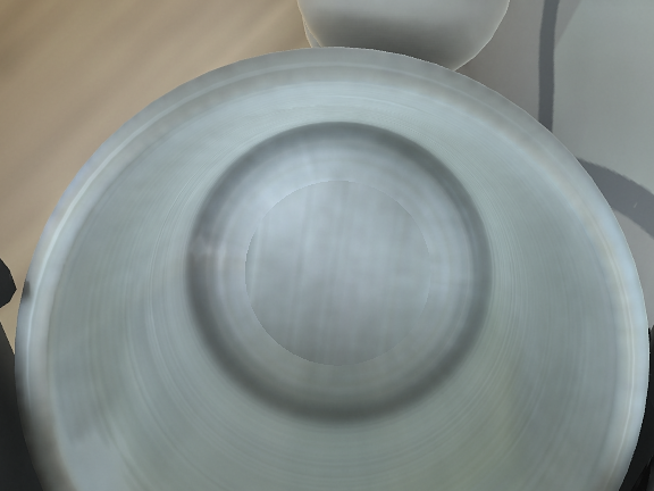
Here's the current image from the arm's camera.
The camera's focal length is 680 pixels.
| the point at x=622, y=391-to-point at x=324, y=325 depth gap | 9.0 centimeters |
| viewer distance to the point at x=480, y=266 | 18.0 centimeters |
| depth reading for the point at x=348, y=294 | 18.3 centimeters |
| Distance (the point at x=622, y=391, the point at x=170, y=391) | 9.3 centimeters |
